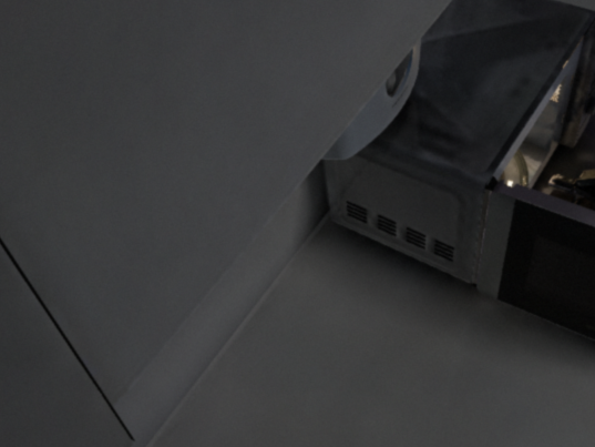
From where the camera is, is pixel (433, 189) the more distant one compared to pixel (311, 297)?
No
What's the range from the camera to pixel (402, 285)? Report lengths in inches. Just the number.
47.6
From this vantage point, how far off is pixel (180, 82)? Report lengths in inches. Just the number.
13.9
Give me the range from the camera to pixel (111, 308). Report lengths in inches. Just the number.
14.9
